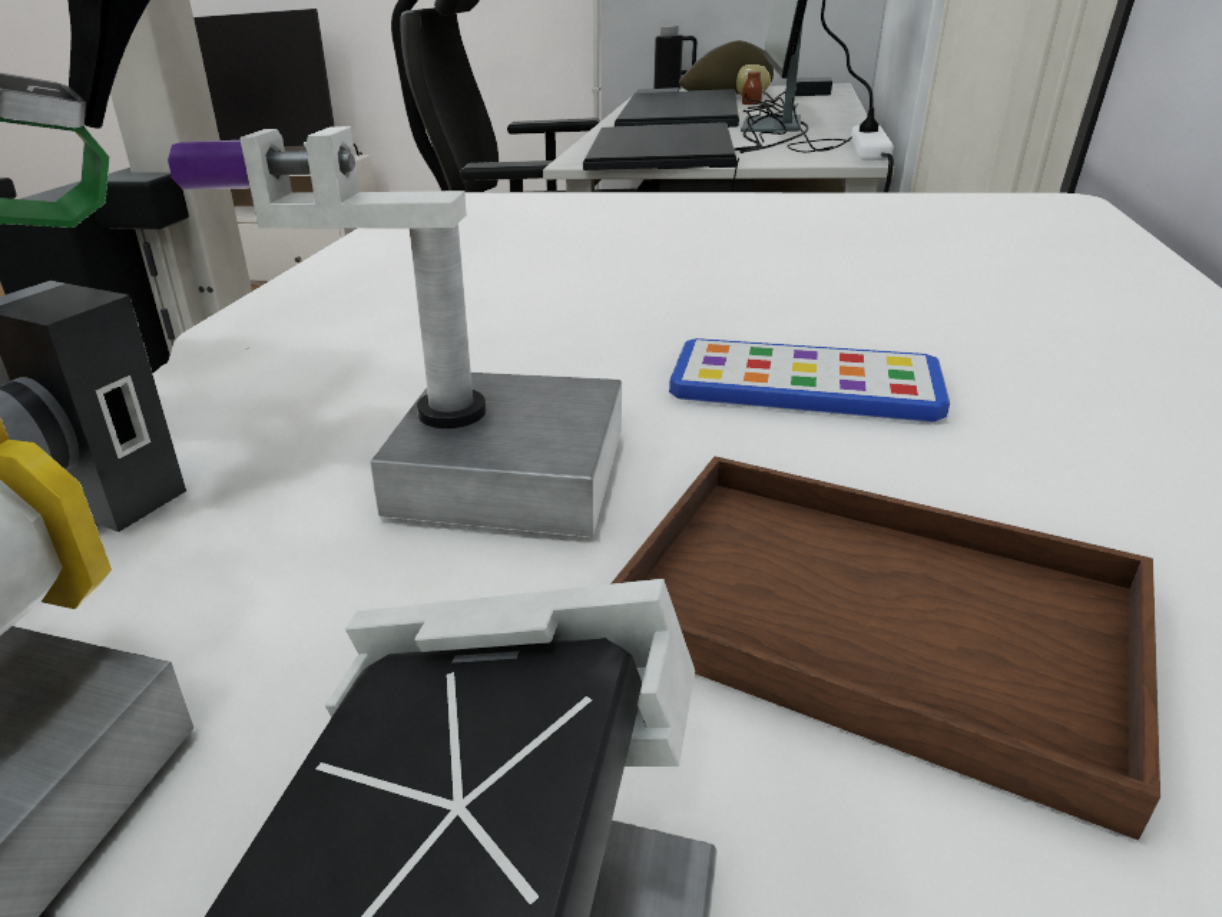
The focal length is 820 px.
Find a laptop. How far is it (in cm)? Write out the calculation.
Pixel: (672, 151)
Endpoints: (589, 149), (733, 144)
Apparent span = √((733 − 589)² + (149 − 144)²) = 144 px
Real span ≈ 26.6 cm
Depth = focal length × real span / apparent span = 820 × 26.6 / 144 = 151.5 cm
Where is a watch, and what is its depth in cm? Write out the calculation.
Pixel: (27, 93)
Endpoints: (19, 224), (30, 77)
Apparent span = √((30 − 19)² + (224 − 77)²) = 147 px
Real span ≈ 5.7 cm
Depth = focal length × real span / apparent span = 820 × 5.7 / 147 = 31.8 cm
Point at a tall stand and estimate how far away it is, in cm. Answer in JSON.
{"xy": [486, 426], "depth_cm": 32.3}
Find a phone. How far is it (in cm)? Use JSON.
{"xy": [802, 377], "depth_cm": 38.5}
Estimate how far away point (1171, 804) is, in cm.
19.4
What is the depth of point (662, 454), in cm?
35.0
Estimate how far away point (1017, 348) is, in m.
0.420
